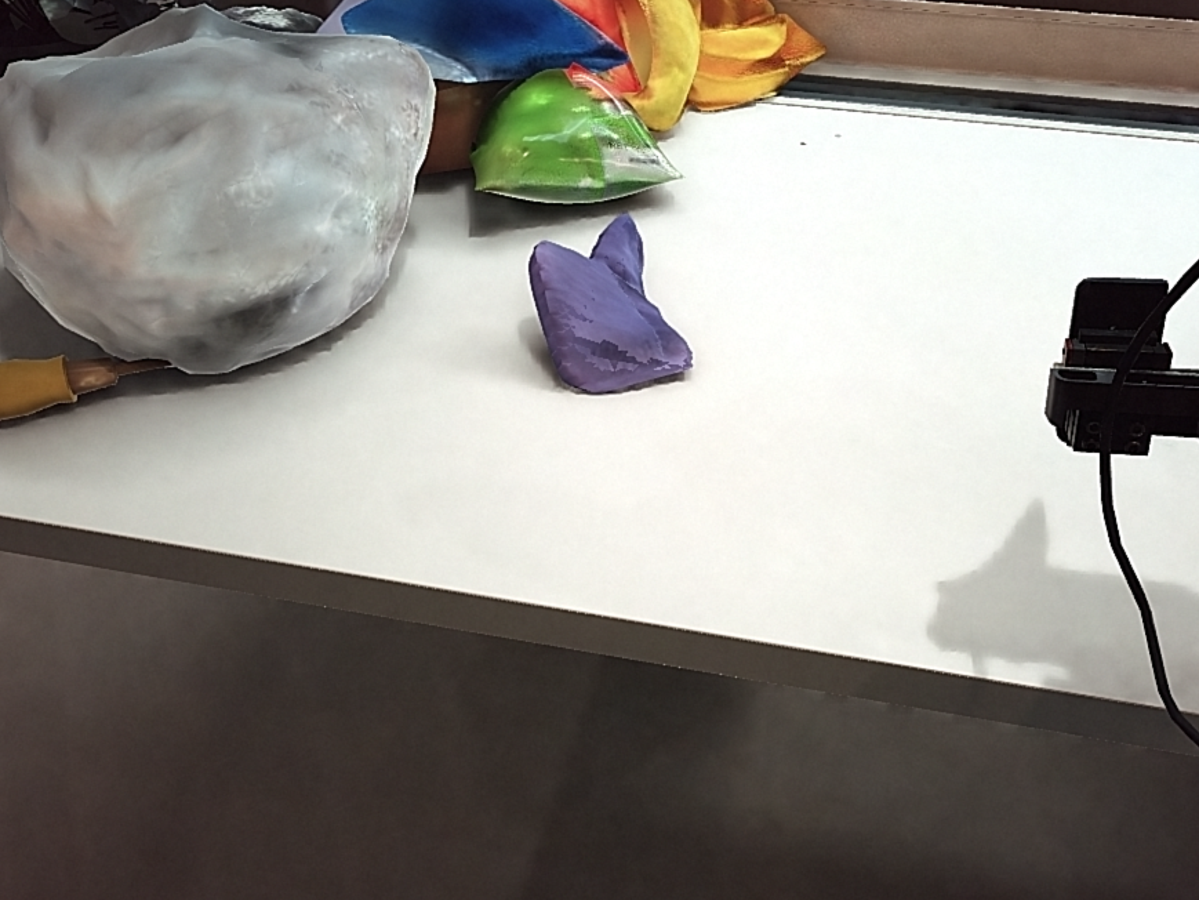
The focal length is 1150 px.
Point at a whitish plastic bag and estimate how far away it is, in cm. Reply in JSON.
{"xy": [138, 158], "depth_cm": 52.4}
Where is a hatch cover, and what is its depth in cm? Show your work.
Position in the image: (1058, 61)
Endpoints: (990, 90), (996, 7)
Size in pixels = sqrt((996 - 990)^2 + (90 - 7)^2) = 83 px
Physical size: about 6.6 cm
Depth = focal length * physical size / size in pixels = 1150 * 6.6 / 83 = 91.4 cm
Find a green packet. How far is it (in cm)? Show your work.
Position in the image: (541, 134)
Endpoints: (476, 135), (651, 135)
Size in pixels = 651 - 476 = 175 px
Physical size: about 11.8 cm
Depth = focal length * physical size / size in pixels = 1150 * 11.8 / 175 = 77.5 cm
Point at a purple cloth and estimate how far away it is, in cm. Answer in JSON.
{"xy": [600, 296], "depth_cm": 60.6}
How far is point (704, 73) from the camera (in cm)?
89.4
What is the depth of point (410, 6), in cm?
76.1
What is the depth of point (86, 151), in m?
0.53
